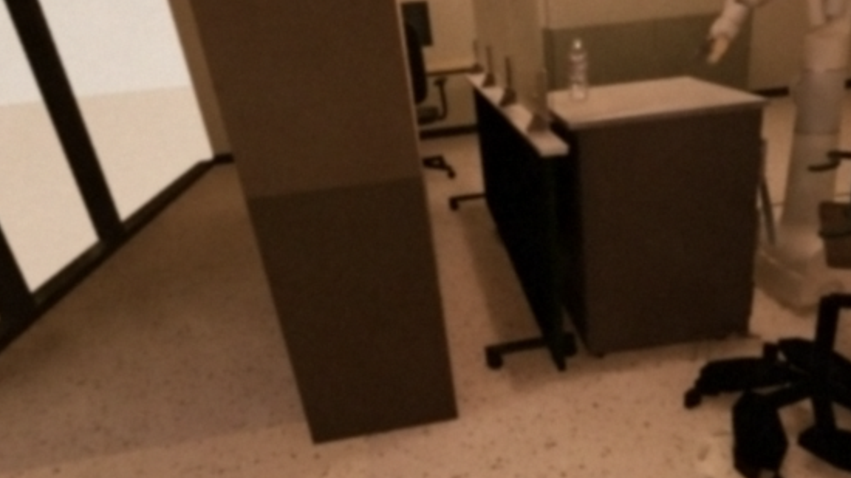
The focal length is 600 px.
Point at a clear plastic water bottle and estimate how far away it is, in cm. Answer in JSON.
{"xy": [581, 81], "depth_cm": 199.5}
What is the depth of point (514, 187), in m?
2.46
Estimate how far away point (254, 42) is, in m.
1.38
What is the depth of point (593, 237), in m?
1.87
